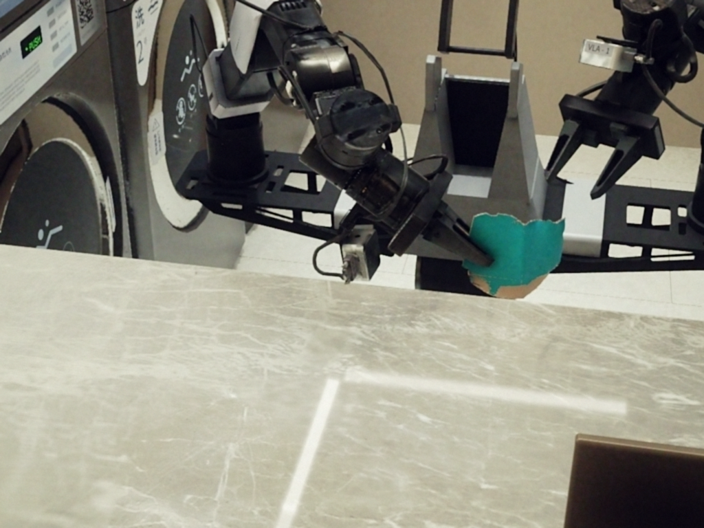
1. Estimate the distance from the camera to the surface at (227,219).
276 cm.
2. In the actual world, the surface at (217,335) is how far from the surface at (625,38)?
51 cm.
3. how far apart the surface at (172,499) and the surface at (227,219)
183 cm.
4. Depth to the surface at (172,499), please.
96 cm.
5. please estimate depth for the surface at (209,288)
124 cm.
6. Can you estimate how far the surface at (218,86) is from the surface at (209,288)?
35 cm.
